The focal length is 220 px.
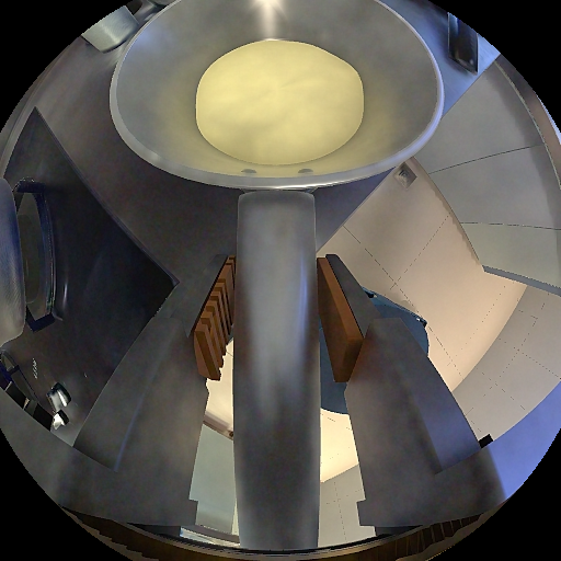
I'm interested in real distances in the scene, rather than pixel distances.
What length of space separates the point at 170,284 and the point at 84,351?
0.161m

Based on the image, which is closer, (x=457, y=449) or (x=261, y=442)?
(x=457, y=449)

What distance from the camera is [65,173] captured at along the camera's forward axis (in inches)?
4.99

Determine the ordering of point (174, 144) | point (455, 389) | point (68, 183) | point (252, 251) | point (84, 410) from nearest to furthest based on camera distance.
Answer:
point (252, 251) < point (174, 144) < point (68, 183) < point (84, 410) < point (455, 389)

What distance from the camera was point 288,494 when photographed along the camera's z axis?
3.4cm

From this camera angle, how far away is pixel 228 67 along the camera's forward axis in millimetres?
104

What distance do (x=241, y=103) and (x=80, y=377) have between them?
34.9cm

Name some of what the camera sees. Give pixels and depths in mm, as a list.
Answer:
- silver pan [331, 83]: 107 mm
- black pan support [38, 323]: 134 mm
- silver stove knob [60, 391]: 177 mm

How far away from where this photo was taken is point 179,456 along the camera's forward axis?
0.99 inches

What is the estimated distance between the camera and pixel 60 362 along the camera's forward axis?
17.6 centimetres

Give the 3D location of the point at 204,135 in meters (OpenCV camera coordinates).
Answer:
(-0.051, -0.097, 0.117)

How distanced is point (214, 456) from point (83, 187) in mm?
1239

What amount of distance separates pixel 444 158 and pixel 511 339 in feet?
4.787

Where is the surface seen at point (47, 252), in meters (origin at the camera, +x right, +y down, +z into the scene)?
(-0.253, -0.030, 0.138)

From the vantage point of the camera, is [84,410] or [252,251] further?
[84,410]

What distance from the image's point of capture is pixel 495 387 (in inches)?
32.91

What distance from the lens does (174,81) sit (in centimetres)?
9.0

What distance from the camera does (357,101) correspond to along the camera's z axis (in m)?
0.111
